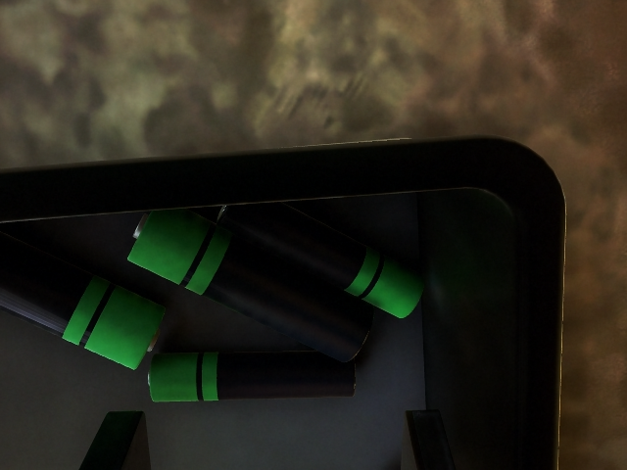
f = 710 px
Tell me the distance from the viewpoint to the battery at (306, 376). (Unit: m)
Approx. 0.149 m

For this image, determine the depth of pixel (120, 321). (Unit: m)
Approx. 0.139 m

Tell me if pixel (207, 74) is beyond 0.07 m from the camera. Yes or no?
Yes

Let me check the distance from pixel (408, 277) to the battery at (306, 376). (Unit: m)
Approx. 0.030 m

